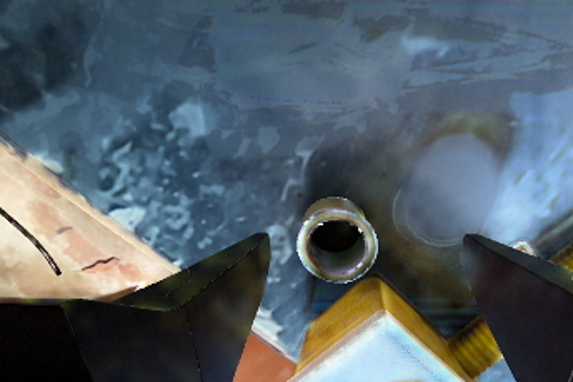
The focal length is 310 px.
Query: Should the jaws be shifted right to match up with the short hollow cylinder seen at column 323, row 266? Return a boolean.
Result: false
Query: Should the jaws be shifted right to match up with the surface at column 440, row 242? Return a boolean.
Result: true
Query: Should the jaws be shifted right to match up with the surface at column 37, row 24? Return a boolean.
Result: false
Query: The short hollow cylinder seen at column 323, row 266: still ahead of the fingertips after they advance 20 mm in the direction they face? Return a boolean.
Result: true
